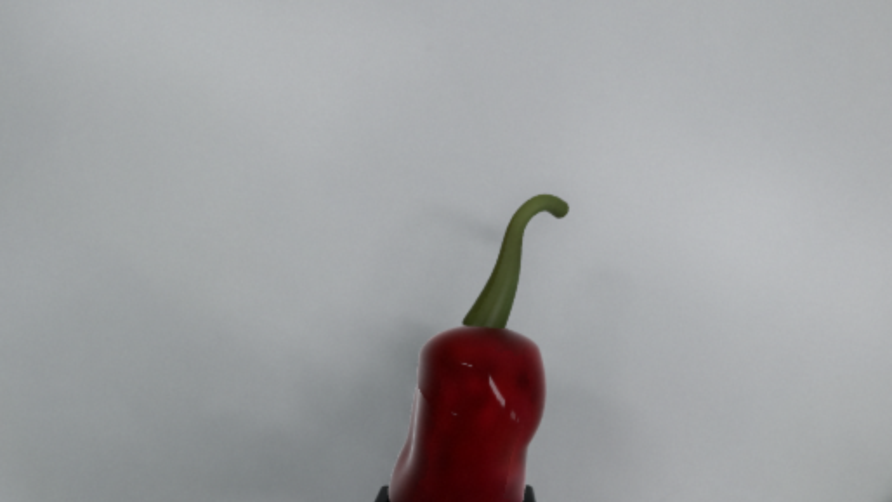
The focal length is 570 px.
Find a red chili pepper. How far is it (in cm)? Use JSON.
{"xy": [457, 422], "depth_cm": 14.2}
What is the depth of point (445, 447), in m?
0.142
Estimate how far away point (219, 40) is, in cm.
22.3
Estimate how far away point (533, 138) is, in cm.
22.4
